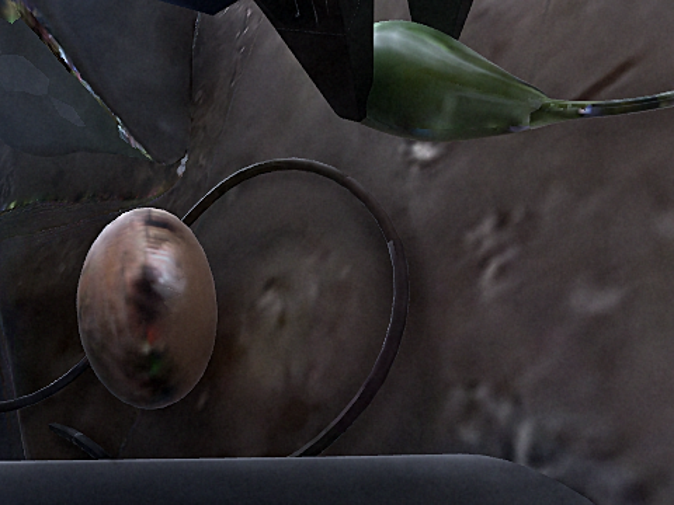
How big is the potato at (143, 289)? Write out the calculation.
Physical size ~ 7.5 cm
Edge pixels: (135, 209), (157, 407)
Size in pixels = sqrt((157 - 135)**2 + (407 - 209)**2) = 199 px
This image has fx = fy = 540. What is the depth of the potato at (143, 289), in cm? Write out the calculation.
Distance from the camera = focal length * physical size / size in pixels = 540 * 7.5 / 199 = 20.4 cm
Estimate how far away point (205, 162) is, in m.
0.285
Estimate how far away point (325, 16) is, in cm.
13.0
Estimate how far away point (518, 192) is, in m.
0.176
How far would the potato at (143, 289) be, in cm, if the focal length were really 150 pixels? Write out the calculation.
Distance from the camera = focal length * physical size / size in pixels = 150 * 7.5 / 199 = 5.7 cm
